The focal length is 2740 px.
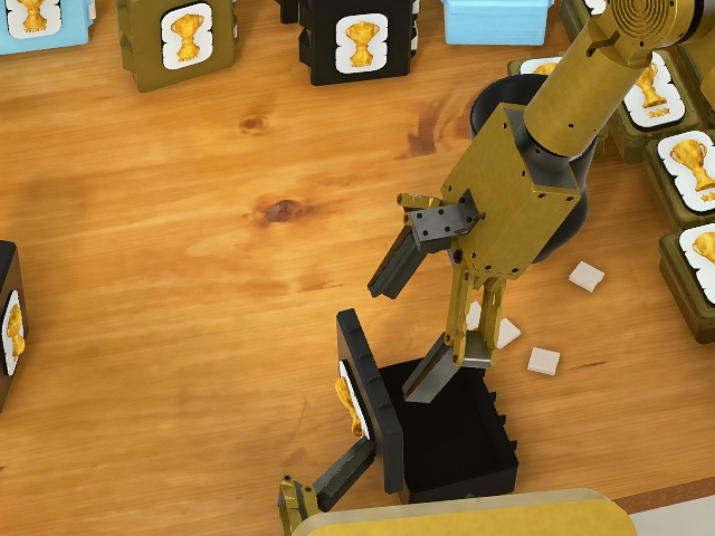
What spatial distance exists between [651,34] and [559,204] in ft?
0.50

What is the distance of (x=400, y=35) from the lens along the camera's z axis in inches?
92.82

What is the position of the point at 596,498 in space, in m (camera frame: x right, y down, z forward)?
(0.107, 0.103, 1.230)

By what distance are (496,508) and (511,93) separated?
1.04 metres

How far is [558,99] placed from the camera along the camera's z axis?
1.85 m

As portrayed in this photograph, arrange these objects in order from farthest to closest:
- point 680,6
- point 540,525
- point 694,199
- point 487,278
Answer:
point 694,199
point 487,278
point 680,6
point 540,525

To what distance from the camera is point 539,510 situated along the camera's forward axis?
1.23m

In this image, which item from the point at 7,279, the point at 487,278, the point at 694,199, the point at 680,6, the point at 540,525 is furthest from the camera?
the point at 694,199

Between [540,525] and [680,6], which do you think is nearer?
[540,525]

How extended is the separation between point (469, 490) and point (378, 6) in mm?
447

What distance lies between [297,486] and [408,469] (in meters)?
0.16

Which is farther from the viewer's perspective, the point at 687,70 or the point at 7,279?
the point at 687,70

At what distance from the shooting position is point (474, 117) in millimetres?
2216

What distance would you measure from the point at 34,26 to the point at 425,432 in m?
0.52

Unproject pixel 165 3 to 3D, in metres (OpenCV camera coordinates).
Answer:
(-0.162, -0.223, 2.314)

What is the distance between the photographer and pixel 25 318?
2212 mm

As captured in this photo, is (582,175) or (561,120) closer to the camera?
(561,120)

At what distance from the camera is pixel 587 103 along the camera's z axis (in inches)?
72.33

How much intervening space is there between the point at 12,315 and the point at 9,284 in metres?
0.03

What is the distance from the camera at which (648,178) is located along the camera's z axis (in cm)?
232.5

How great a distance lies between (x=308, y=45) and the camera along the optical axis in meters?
2.36

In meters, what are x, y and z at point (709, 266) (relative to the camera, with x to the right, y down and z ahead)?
(0.286, -0.001, 2.223)

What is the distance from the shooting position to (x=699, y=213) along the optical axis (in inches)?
89.01
